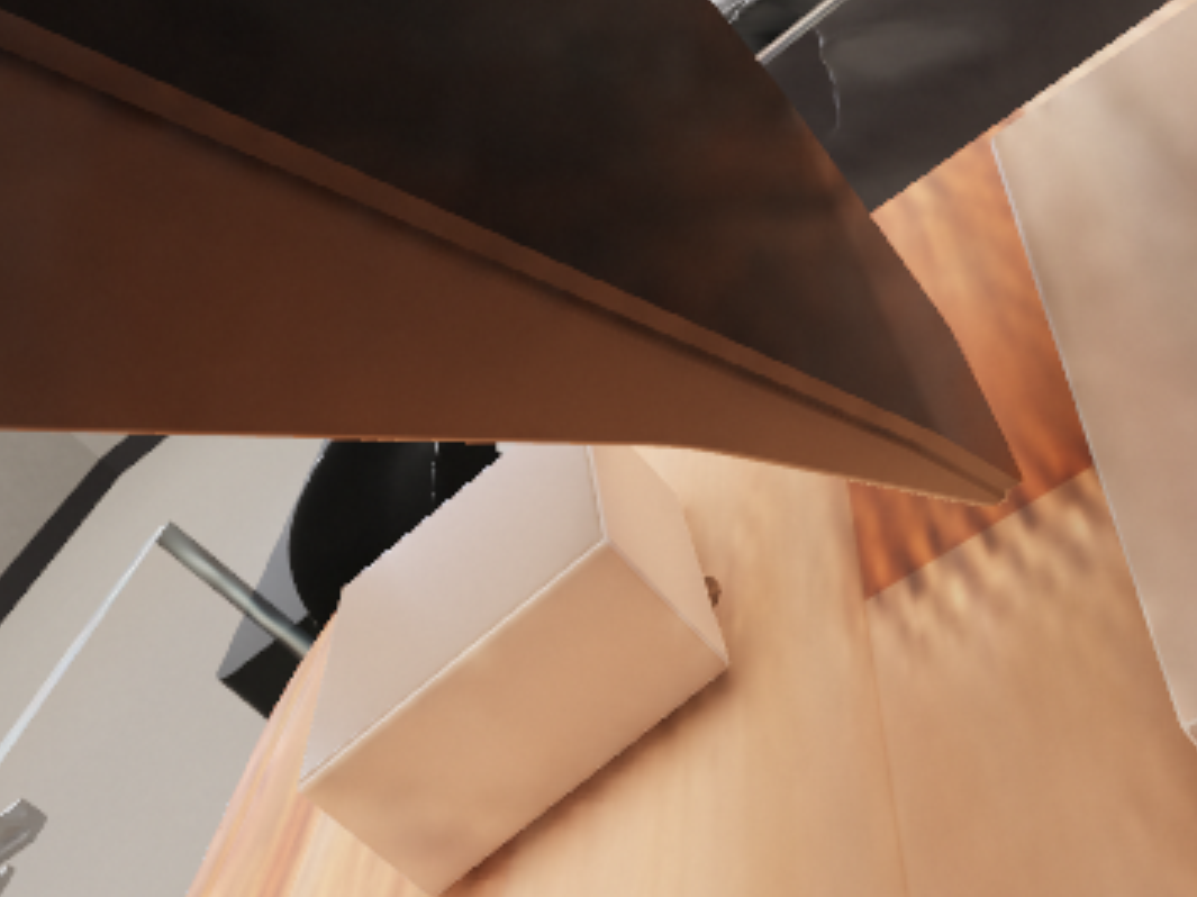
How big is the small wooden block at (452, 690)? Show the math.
Actual size ~ 3.7 cm
Edges: (313, 802), (681, 508)
Size in pixels = sqrt((681 - 313)**2 + (802 - 508)**2) = 471 px
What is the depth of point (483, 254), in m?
0.040
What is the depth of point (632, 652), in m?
0.090
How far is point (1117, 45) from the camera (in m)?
0.131
